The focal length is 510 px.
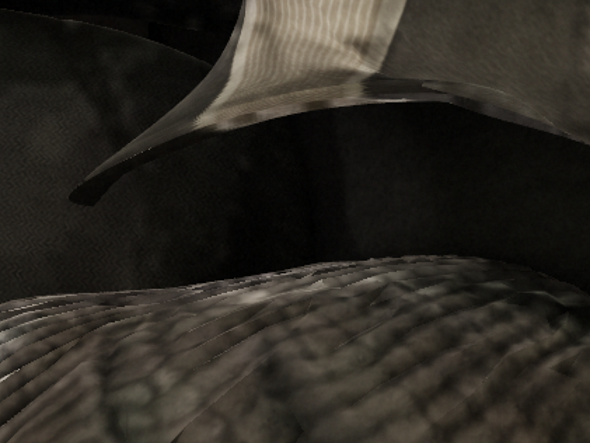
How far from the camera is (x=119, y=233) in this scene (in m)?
0.34

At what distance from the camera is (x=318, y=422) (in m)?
0.15

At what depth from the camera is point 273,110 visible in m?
0.17

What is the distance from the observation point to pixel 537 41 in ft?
0.41

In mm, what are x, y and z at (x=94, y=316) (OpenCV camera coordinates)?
(-79, 37, 218)

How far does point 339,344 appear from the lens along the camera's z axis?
0.17 metres

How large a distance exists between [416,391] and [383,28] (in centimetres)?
11.3

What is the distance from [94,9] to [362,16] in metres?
0.34

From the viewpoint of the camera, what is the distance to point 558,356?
0.549 ft

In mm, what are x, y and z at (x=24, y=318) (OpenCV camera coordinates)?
(-107, 39, 223)

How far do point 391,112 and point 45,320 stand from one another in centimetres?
24.2

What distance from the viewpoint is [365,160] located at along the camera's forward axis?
0.37 m

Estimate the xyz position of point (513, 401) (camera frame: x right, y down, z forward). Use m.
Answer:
(0.068, 0.056, 0.154)

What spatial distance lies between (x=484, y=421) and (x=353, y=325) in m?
0.05

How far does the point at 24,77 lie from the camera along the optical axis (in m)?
0.38

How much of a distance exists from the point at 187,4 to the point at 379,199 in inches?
9.30

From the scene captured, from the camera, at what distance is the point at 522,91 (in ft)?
0.42
